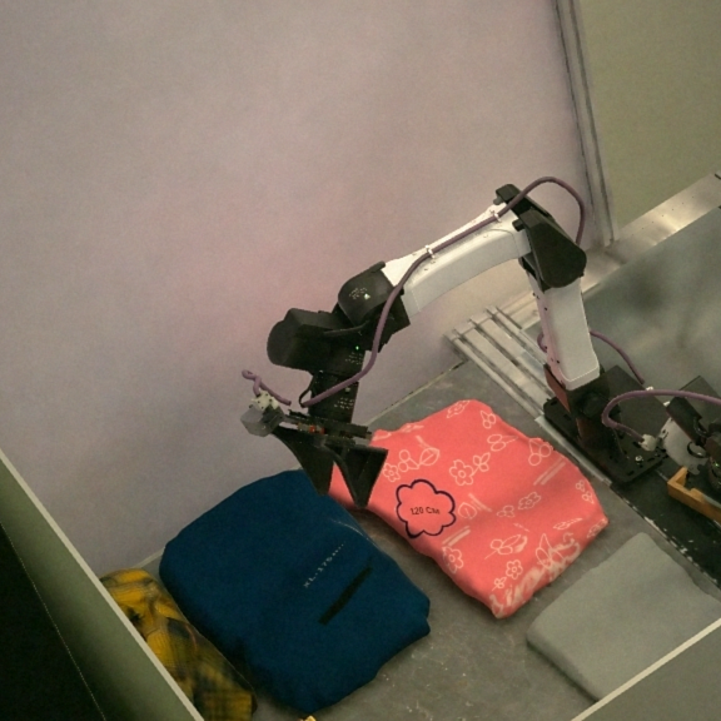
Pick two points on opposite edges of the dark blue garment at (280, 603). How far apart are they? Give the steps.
Physical span ≈ 24.7 cm
Opposite edges: (228, 654), (361, 527)
Apparent span = √((361 - 228)² + (654 - 527)²) = 184 px
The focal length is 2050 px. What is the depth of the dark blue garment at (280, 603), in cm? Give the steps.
Distance from the camera = focal length · physical span / apparent span = 2050 · 24.7 / 184 = 275.2 cm
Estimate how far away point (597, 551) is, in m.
2.766
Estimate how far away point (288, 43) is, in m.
2.655
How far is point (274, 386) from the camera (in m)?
2.975
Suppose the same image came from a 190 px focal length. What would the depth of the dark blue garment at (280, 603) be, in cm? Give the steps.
Distance from the camera = focal length · physical span / apparent span = 190 · 24.7 / 184 = 25.5 cm
